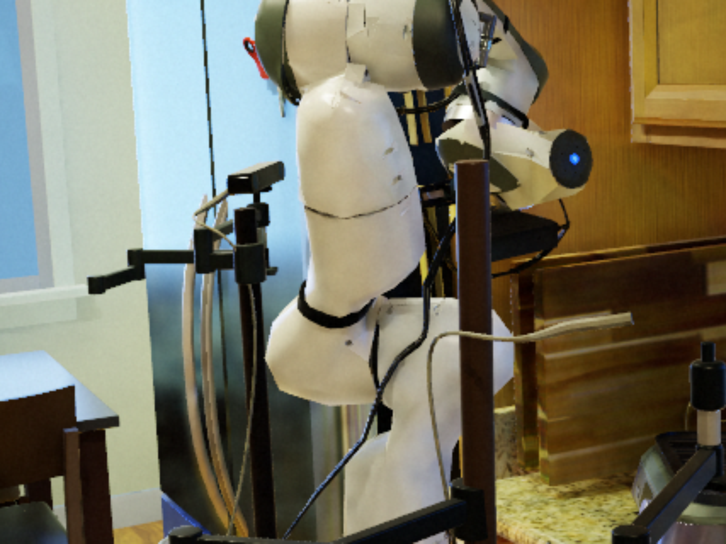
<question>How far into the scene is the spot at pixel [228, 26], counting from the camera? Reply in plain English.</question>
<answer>2.31 m or so.</answer>
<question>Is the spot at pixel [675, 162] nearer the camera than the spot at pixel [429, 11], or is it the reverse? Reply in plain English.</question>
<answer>Looks like the spot at pixel [429, 11].</answer>
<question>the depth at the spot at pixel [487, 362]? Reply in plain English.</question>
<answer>It's 1.20 m away.</answer>
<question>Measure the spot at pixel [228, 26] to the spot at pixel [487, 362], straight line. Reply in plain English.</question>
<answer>Straight line: 1.24 m.</answer>
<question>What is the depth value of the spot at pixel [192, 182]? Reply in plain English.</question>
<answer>Maybe 2.54 m.</answer>
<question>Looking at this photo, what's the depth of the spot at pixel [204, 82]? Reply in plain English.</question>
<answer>Roughly 2.43 m from the viewpoint.</answer>
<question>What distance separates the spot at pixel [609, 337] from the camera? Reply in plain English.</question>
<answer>It's 2.06 m away.</answer>
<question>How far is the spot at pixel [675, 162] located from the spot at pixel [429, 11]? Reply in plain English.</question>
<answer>roughly 1.02 m</answer>
